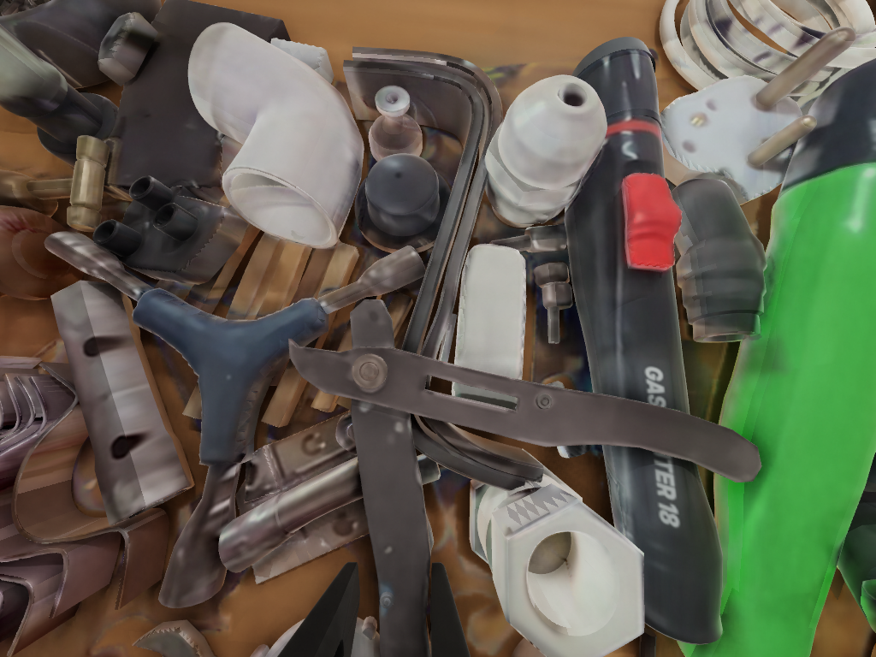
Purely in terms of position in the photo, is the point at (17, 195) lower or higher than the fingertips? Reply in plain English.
In the photo, the point at (17, 195) appears higher than the fingertips.
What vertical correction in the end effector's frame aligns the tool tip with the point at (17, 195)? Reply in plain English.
For the arm to point straight at the point at (17, 195), its up/down shift in the gripper frame is 111 mm up.
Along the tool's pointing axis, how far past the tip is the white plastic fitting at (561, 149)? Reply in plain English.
Roughly 20 mm ahead of the tips.
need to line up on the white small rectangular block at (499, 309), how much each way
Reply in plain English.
31 mm to the right and 75 mm up, then it's aligned.
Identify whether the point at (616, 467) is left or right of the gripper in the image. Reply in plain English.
right
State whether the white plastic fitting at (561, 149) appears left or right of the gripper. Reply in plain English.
Right!
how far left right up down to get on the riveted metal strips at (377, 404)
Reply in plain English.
4 mm to the left and 52 mm up, roughly.
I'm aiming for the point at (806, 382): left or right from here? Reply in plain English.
I'm going with right.
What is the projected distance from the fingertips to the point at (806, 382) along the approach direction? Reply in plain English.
The point at (806, 382) is 7 mm ahead.
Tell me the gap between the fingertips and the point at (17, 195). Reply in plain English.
My estimate: 174 mm.
